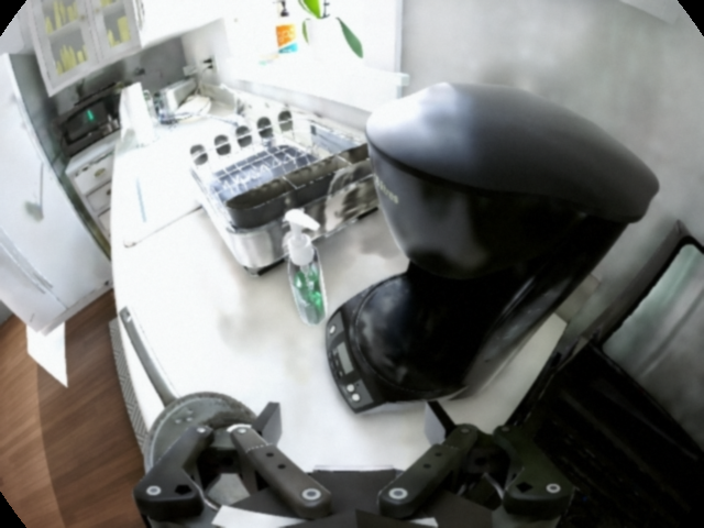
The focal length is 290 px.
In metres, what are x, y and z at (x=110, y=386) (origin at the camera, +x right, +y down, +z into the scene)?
(-1.365, 0.693, 1.122)

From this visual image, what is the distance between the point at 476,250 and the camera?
155 millimetres

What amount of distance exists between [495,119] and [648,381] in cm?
34.1

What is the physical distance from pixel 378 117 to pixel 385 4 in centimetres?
40.3

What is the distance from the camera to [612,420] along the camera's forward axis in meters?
0.25

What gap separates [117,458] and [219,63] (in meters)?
2.06

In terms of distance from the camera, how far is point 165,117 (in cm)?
110.1

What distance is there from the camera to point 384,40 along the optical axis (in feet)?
1.36

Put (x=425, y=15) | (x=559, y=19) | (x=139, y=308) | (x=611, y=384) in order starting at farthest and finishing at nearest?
(x=139, y=308) > (x=425, y=15) > (x=611, y=384) > (x=559, y=19)

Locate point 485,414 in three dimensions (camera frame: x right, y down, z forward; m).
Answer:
(0.173, 0.194, 0.311)

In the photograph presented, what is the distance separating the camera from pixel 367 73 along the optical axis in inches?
18.94

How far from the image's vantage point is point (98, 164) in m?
1.16

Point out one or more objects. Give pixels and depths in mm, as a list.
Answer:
- dish rack utensil holder (272, 196): 422 mm
- bottle (310, 285): 336 mm
- orange container (283, 31): 593 mm
- black coffee maker (538, 216): 122 mm
- stove grate (582, 409): 265 mm

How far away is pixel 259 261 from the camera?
0.41 metres

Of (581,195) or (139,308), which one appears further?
(139,308)

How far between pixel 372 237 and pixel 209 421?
40.6 centimetres

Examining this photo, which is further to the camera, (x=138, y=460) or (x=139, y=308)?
(x=138, y=460)

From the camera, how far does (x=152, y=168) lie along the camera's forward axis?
911 millimetres
